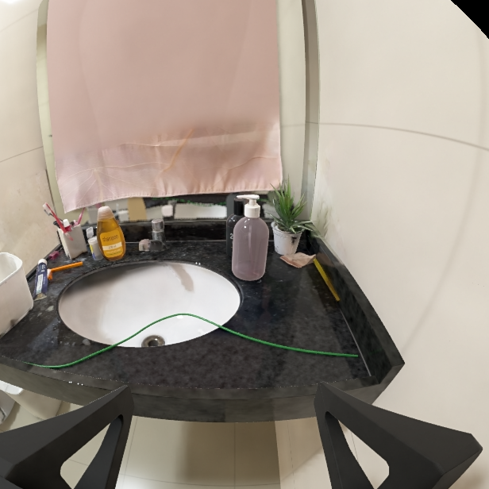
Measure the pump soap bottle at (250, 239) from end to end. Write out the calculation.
True size ≈ 13.0 cm
Edges: (248, 280), (252, 217)
Size in pixels = √((252 − 248)² + (280 − 217)²) = 63 px
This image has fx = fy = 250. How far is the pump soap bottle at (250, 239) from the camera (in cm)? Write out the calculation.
Depth = focal length × true size / size in pixels = 250 × 13.0 / 63 = 51.6 cm
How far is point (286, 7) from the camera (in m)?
0.341
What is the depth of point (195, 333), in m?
0.581
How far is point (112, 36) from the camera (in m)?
0.381
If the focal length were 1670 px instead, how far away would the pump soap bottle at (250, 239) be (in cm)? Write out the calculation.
Depth = focal length × true size / size in pixels = 1670 × 13.0 / 63 = 344.6 cm
